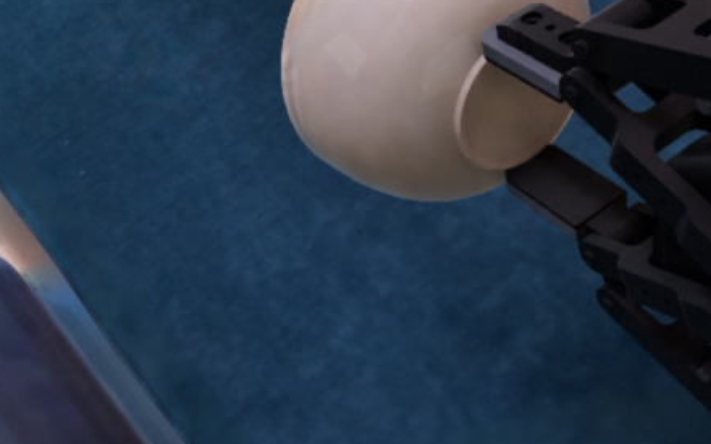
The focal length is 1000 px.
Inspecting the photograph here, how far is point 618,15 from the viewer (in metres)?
0.253

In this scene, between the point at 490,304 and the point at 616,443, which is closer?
the point at 616,443

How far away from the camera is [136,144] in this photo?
1.935 feet

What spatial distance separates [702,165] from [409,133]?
0.100 m

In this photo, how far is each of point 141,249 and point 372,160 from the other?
10.29 inches

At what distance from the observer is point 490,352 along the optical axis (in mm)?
515

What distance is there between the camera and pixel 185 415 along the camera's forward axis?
512 mm

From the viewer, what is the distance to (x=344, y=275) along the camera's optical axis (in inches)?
21.31

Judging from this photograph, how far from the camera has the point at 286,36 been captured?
33.2cm

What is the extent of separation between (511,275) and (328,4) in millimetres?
255

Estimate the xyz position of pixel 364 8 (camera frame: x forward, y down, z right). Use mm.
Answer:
(309, -66, 3)

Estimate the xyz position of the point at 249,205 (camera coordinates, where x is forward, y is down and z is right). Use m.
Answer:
(0.565, -0.009, -0.060)

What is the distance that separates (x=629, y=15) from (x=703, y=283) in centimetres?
7.5

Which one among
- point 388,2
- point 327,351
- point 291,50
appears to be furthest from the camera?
point 327,351

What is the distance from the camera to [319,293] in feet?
1.763

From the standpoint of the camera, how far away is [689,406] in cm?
49.5

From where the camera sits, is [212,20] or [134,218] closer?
[134,218]

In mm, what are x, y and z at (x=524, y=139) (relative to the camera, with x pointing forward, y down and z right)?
(337, -28, 57)

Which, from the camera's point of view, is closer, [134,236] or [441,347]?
[441,347]

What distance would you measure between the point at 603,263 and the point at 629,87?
0.299 metres

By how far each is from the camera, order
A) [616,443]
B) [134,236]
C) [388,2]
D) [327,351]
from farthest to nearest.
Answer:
[134,236]
[327,351]
[616,443]
[388,2]

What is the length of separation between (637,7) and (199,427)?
13.21 inches

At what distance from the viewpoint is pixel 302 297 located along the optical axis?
0.537 m
